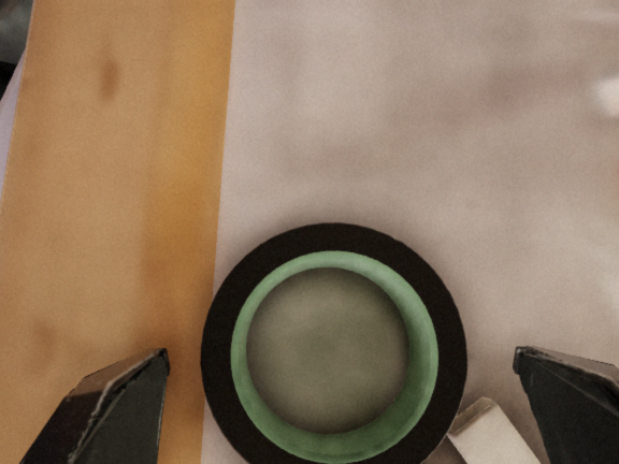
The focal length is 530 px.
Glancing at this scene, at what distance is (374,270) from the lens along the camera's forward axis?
0.110m

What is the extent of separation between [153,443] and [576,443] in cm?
7.0

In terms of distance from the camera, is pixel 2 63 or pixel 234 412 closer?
pixel 234 412

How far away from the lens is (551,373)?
0.300 feet

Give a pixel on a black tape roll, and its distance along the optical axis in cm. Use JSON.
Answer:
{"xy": [444, 333], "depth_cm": 10.6}

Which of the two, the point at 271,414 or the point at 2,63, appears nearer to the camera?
the point at 271,414

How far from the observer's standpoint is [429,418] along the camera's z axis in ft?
0.338

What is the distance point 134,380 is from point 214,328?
0.067 ft

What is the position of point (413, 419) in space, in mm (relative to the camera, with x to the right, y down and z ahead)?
(20, 36, 103)

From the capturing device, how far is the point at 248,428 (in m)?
0.101

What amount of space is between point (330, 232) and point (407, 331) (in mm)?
33

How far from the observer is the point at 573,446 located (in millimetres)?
85

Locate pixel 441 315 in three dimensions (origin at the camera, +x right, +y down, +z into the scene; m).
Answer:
(0.026, 0.017, 0.106)

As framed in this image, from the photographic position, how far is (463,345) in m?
0.105

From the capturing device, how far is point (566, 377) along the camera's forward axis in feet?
0.278

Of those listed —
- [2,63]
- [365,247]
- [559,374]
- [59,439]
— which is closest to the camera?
[59,439]

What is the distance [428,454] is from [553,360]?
0.099 feet

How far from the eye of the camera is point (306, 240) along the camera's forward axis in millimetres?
108
